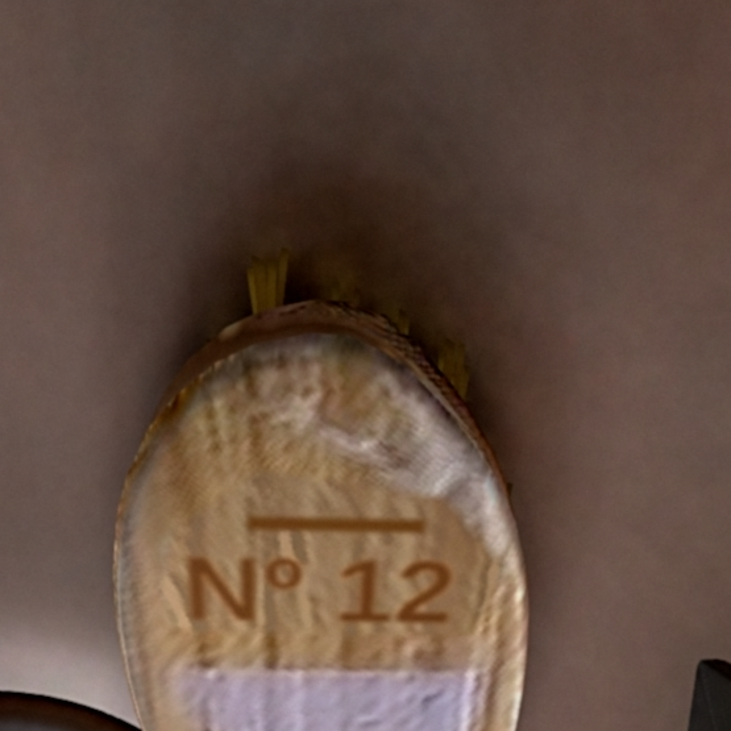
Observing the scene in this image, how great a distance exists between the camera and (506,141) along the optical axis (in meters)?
0.15

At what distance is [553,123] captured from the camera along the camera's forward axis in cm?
14.6

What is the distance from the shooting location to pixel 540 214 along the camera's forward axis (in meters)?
0.15

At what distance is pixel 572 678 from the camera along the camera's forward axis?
0.20m

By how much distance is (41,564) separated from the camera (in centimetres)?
18.4

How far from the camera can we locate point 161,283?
156mm

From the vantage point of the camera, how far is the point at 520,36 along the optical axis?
0.14 m

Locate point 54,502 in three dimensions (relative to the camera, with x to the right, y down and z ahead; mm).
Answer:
(-51, 23, 176)

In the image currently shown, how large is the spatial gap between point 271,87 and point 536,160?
1.42 inches

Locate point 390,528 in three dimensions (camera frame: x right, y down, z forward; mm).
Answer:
(3, 22, 144)

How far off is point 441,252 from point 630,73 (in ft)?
0.11

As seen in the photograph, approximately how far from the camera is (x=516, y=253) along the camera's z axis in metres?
0.15

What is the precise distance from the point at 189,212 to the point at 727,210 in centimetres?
7.4
